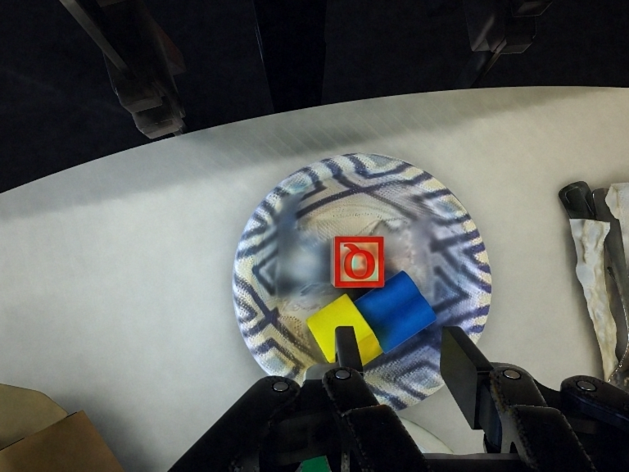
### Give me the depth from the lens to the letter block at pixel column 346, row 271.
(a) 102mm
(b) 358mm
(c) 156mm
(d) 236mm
d

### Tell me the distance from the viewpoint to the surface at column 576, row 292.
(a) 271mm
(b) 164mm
a

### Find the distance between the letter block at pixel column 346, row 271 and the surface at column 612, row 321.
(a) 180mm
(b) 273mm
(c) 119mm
a

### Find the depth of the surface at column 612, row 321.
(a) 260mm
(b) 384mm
a

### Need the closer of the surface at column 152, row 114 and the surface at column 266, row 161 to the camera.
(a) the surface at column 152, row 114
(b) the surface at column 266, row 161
a

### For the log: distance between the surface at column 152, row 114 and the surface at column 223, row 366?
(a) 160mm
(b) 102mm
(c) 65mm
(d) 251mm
a

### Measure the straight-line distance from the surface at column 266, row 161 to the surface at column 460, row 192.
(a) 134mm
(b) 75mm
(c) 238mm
a

